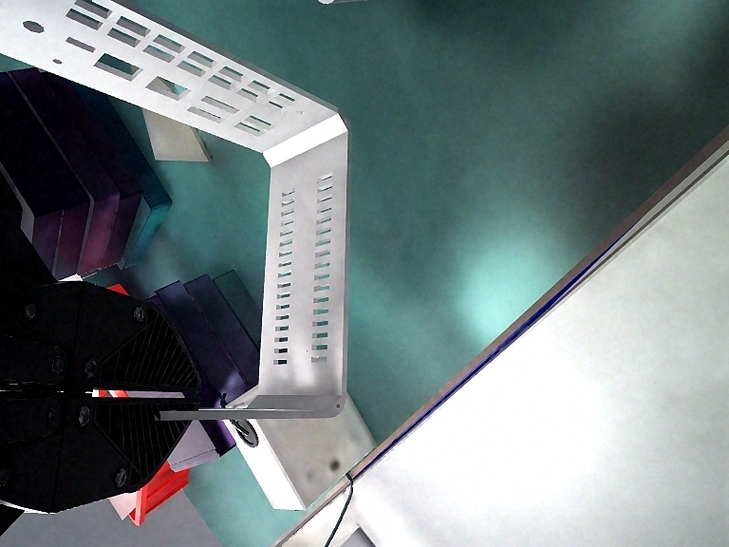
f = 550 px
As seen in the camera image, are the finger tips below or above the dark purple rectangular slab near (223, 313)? Below.
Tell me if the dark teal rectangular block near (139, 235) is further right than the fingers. Nope.
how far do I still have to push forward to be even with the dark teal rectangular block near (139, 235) 28.0 centimeters.
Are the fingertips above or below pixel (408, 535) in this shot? Above.
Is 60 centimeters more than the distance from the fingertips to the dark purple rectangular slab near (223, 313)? Yep.
